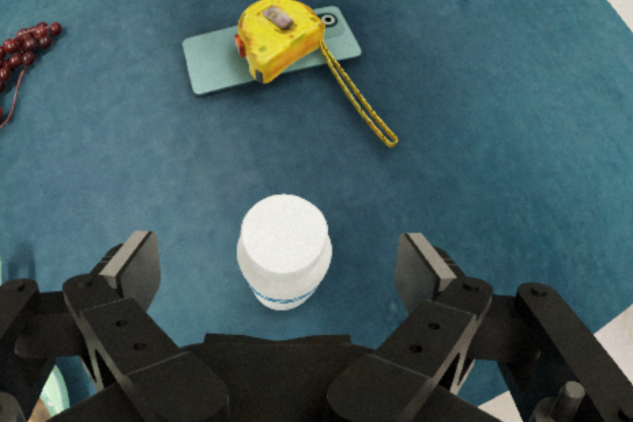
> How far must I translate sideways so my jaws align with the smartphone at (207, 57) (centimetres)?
6.7 cm to the left
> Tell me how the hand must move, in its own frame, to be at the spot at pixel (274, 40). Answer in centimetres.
0.4 cm to the left, 9.0 cm up, 22.8 cm forward
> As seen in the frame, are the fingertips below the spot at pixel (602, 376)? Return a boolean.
false
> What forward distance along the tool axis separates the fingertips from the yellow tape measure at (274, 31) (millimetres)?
about 234 mm
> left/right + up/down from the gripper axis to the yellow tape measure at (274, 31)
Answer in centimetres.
0.4 cm to the left, 9.7 cm up
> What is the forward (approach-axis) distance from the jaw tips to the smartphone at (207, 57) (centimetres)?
about 26.0 cm
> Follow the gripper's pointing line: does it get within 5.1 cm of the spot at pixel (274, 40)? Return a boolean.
false
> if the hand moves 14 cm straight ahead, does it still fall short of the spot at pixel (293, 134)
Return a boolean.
true
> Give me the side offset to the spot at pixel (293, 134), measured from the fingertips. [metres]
0.013 m to the right
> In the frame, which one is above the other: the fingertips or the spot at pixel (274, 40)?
the spot at pixel (274, 40)
